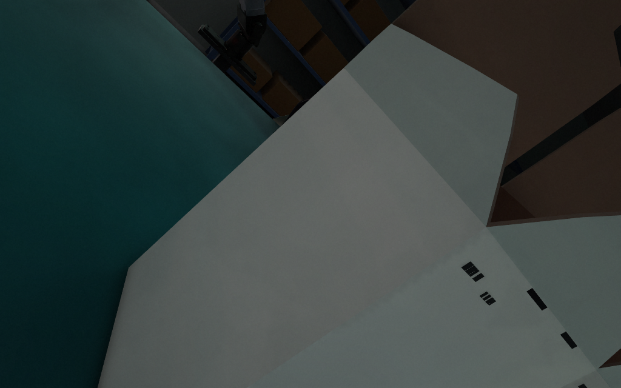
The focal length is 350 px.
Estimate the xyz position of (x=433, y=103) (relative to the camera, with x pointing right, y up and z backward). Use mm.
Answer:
(51, 38, -147)

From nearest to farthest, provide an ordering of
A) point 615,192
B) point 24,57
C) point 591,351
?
point 591,351
point 615,192
point 24,57

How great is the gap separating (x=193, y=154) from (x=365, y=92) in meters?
0.36

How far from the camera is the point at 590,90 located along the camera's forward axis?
26.7 cm

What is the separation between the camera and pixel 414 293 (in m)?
0.12

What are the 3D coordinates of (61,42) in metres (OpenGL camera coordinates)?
(-0.299, 0.182, -0.422)

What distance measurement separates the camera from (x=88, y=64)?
437 millimetres

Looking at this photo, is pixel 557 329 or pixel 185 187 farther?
pixel 185 187

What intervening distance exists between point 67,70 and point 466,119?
1.436 feet

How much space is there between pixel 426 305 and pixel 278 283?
0.06 meters

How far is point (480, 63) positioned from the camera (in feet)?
0.78

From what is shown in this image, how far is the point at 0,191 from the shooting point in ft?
0.80

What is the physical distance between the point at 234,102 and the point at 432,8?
664mm

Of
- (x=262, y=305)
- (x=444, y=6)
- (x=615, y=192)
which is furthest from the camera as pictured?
(x=615, y=192)

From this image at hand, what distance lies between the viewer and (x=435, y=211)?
0.12m

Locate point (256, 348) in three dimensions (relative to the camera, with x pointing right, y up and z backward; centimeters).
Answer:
(-2.2, -6.2, -14.1)

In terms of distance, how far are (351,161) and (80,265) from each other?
216mm

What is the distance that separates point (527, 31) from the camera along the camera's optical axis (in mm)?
230

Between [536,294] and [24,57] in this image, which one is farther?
[24,57]

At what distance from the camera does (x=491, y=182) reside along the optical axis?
11.1 centimetres

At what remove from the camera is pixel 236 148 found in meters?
0.64

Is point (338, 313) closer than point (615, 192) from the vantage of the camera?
Yes

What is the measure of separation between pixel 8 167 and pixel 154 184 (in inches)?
5.28
